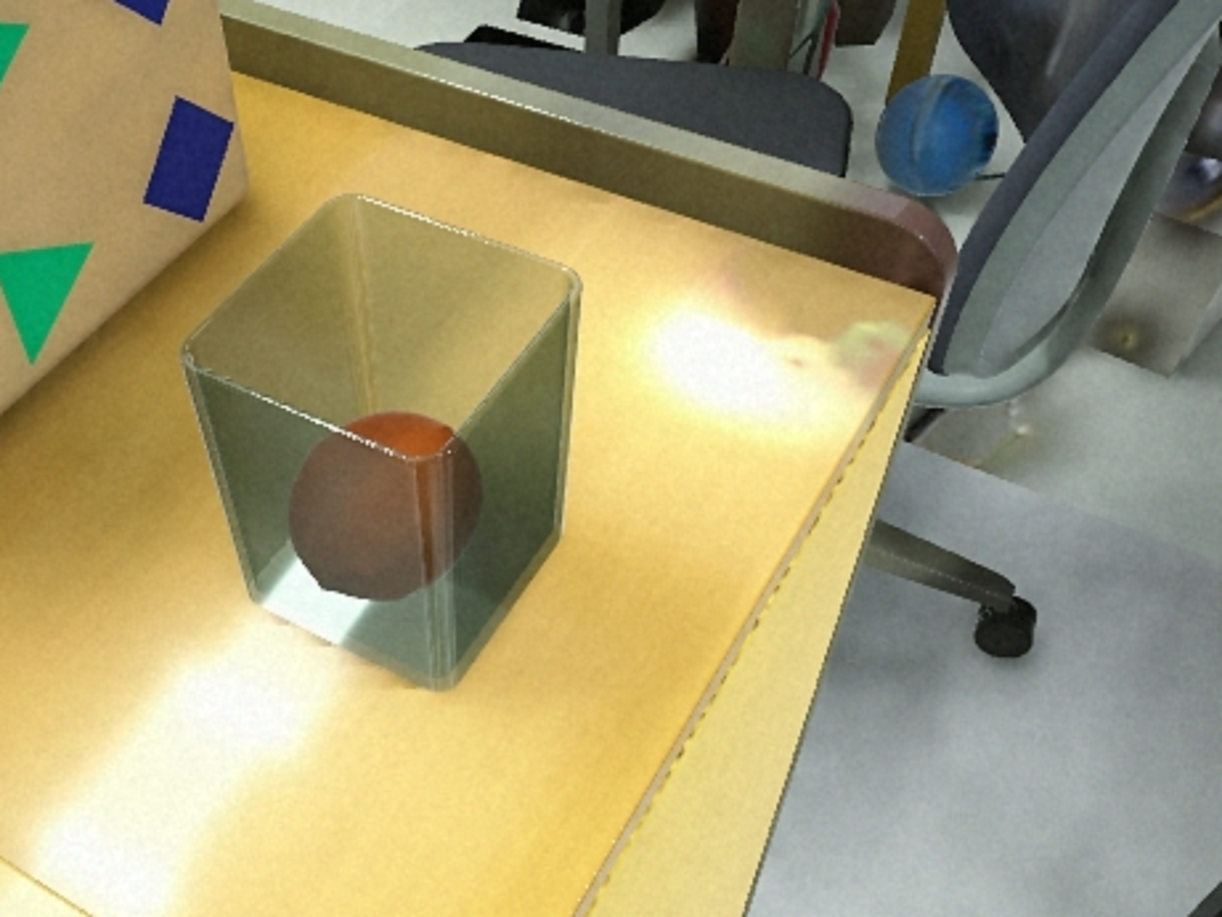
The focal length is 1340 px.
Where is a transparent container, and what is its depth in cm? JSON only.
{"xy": [380, 292], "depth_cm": 29.7}
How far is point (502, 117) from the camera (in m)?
0.403
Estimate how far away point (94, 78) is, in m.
0.329
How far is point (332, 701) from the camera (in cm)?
29.6
